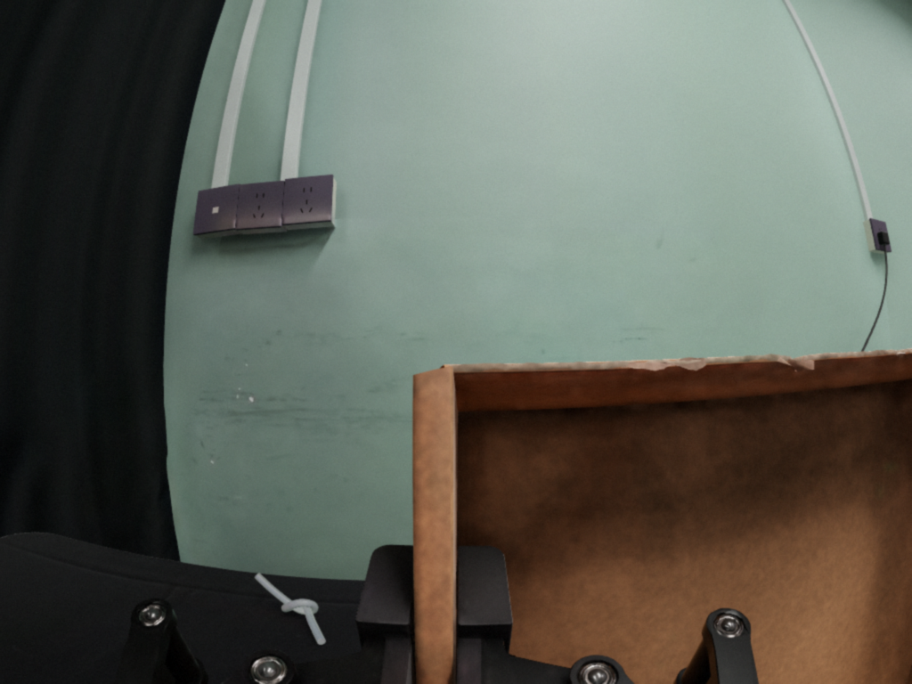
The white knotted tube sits 32.9cm from the gripper's fingertips.
